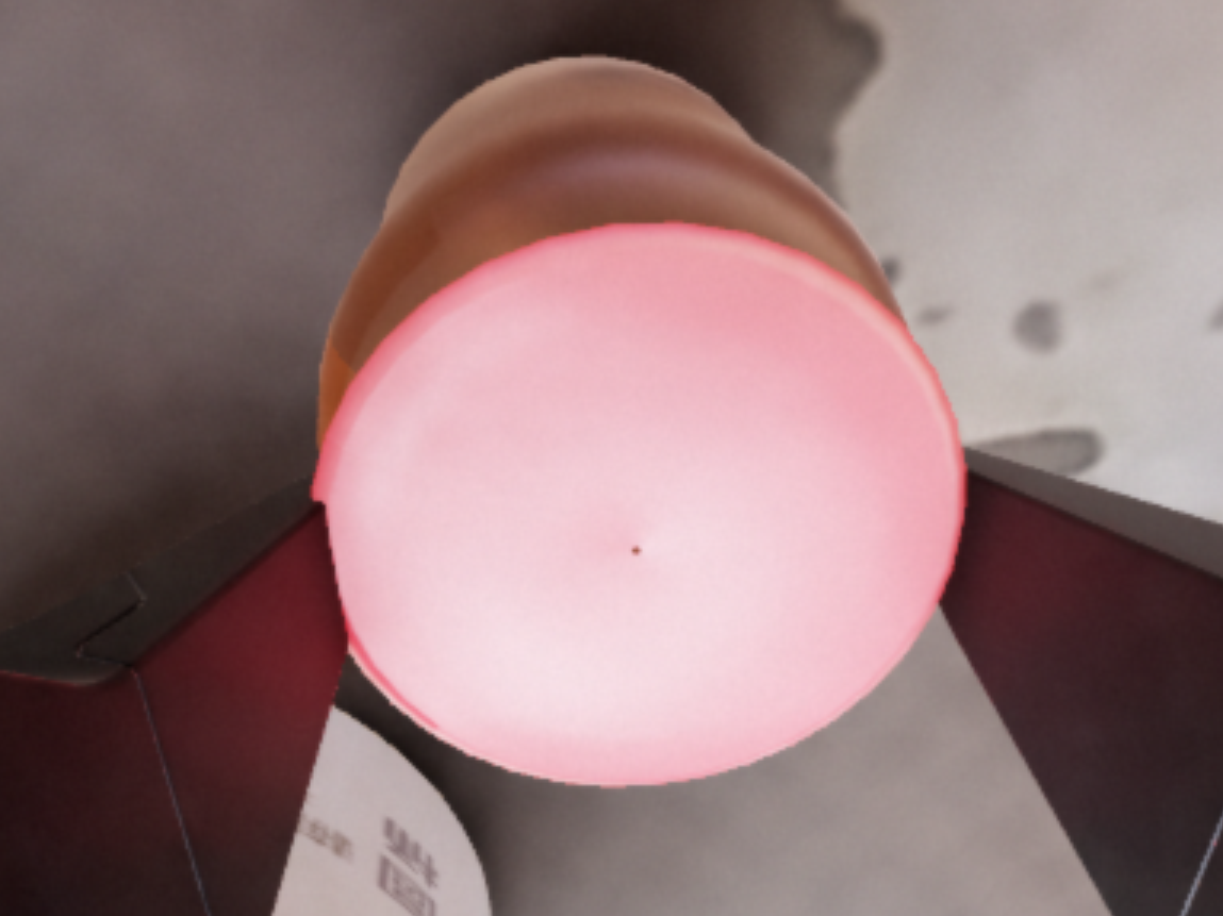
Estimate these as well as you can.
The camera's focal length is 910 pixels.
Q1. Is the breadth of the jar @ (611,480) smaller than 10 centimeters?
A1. yep

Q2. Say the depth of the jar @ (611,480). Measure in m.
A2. 0.094 meters

